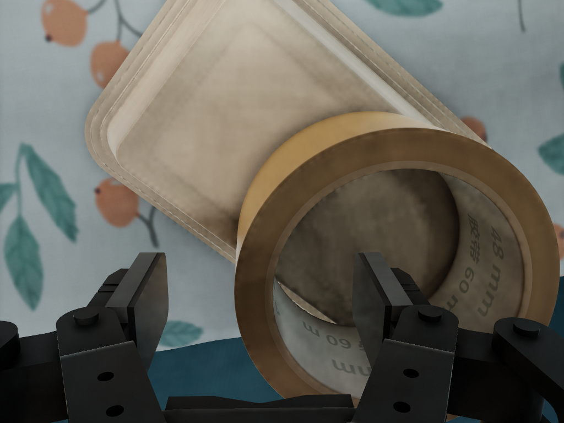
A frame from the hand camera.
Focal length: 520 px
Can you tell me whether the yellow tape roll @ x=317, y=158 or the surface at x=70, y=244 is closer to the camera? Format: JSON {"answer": "yellow tape roll @ x=317, y=158"}
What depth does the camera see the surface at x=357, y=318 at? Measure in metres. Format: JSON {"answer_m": 0.150}
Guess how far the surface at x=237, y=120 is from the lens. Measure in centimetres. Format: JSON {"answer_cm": 18.7}
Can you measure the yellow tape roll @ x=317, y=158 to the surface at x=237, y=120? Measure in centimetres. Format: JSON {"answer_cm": 5.6}
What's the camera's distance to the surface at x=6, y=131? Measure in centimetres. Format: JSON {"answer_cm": 23.2}
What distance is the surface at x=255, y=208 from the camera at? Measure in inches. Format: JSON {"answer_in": 5.9}
